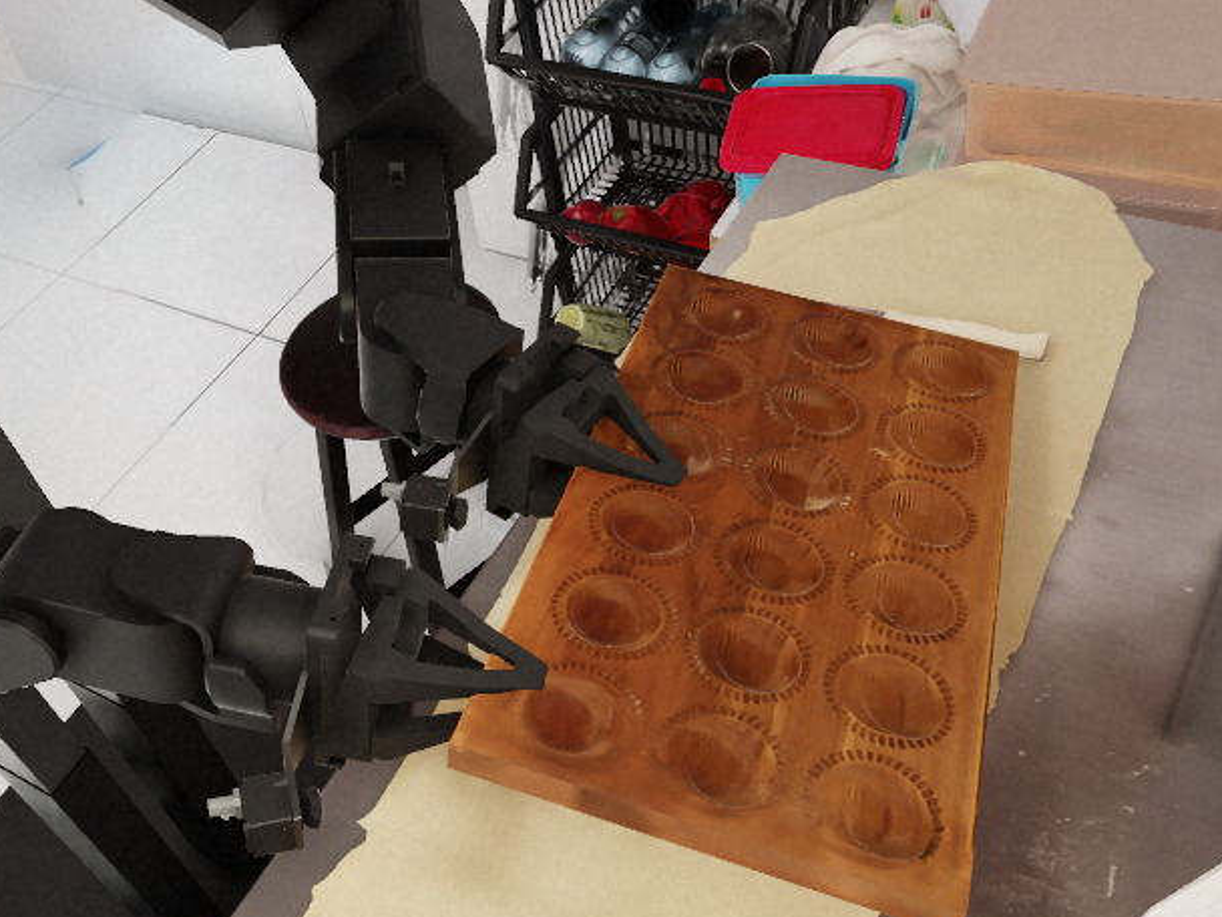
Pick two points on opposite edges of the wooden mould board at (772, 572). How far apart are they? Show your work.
Real size: about 22.1 cm
Endpoints: (561, 502), (992, 646)
Apparent size = sqrt((992 - 561)^2 + (646 - 502)^2) = 454 px
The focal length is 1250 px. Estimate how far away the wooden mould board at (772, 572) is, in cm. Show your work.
Distance from the camera = focal length * real size / apparent size = 1250 * 22.1 / 454 = 60.8 cm
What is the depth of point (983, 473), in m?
0.683
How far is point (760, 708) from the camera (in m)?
0.564
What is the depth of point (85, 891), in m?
1.374
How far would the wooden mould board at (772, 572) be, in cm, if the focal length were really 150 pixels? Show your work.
Distance from the camera = focal length * real size / apparent size = 150 * 22.1 / 454 = 7.3 cm
